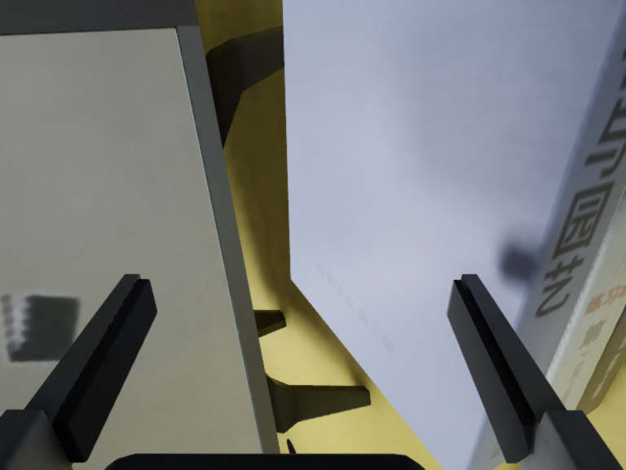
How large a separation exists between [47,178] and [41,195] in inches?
0.44

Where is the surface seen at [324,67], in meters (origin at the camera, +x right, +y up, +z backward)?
(0.005, 0.074, -0.186)

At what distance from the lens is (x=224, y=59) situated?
12.64 inches

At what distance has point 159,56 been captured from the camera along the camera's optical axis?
275mm

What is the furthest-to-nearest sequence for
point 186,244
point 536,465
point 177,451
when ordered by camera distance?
point 177,451
point 186,244
point 536,465

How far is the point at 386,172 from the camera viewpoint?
16.4 centimetres

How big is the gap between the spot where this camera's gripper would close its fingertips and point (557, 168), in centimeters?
7.3

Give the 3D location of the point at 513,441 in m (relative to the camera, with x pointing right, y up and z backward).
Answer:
(0.038, -0.039, -0.080)

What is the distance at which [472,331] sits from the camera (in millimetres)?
101

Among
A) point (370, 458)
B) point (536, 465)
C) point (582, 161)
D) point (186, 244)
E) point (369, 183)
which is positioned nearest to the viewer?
point (370, 458)

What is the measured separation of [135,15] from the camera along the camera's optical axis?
265 mm

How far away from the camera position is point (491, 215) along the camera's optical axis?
0.12m

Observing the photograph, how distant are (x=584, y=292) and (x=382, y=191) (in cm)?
7.8

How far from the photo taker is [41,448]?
0.242ft

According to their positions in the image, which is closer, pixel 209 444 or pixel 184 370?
pixel 184 370

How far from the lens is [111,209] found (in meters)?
0.28

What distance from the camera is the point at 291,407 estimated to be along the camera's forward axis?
0.42m

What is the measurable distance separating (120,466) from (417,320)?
0.15 metres

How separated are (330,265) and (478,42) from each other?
14.0 centimetres

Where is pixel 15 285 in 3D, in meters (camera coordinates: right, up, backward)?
(-0.187, -0.031, -0.264)

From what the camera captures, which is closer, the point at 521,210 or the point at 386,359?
the point at 521,210

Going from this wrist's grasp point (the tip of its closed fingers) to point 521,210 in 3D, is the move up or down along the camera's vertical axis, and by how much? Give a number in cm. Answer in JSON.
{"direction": "up", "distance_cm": 2.4}

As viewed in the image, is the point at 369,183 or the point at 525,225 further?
the point at 369,183

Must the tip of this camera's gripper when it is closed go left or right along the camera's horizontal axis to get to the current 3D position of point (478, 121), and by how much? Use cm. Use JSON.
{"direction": "right", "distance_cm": 5.1}

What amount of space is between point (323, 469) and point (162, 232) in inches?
11.46

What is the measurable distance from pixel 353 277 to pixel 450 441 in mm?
82

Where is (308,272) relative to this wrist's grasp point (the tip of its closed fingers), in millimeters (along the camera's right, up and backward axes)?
(1, -6, -143)
